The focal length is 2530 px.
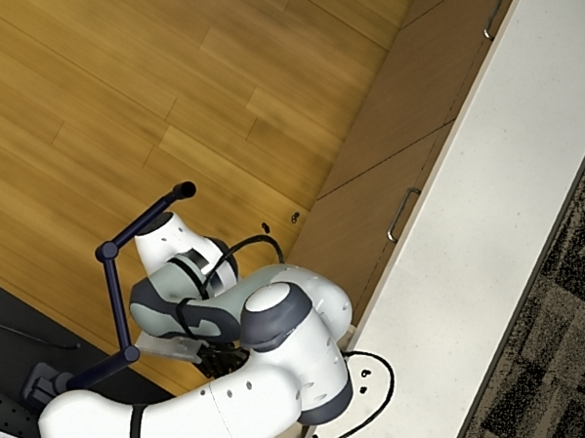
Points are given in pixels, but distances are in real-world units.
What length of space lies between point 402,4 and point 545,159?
104.0 centimetres

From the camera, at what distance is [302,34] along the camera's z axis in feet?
16.981

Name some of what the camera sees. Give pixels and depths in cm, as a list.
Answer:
- low cabinet door (432, 47): 486.0 cm

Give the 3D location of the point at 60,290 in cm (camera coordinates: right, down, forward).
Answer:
(-44.5, 13.7, 484.5)

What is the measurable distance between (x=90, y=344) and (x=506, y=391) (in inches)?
72.82

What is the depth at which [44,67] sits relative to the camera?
16.199 feet

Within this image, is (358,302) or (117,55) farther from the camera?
(117,55)

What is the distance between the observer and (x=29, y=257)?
190.42 inches

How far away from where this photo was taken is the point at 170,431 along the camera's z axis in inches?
136.52

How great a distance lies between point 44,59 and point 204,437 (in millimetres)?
1641

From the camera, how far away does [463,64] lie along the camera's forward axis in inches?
180.82

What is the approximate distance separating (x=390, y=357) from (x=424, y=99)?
731mm

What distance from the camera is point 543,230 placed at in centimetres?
429.0

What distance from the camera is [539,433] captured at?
220.6cm

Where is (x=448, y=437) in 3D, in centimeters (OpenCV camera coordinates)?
(25.4, 35.5, 413.2)

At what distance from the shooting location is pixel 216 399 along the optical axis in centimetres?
347.0
